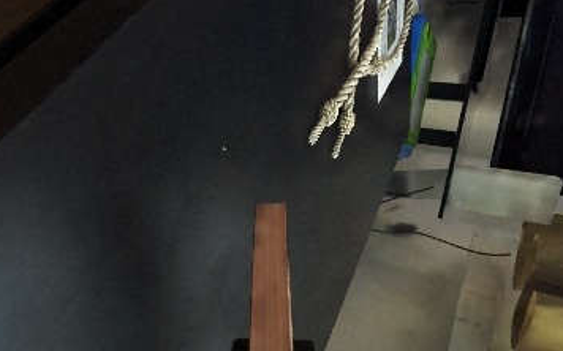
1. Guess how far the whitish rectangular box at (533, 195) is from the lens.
Around 876 mm.
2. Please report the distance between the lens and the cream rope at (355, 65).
442 mm from the camera.
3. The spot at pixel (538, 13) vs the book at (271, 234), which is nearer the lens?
The book at (271, 234) is closest.
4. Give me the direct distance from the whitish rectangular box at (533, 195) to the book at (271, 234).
Roughly 892 mm in a straight line.
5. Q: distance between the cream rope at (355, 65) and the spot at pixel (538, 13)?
About 821 mm.
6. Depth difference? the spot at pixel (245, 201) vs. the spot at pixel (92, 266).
The spot at pixel (245, 201) sits 120 mm further back.
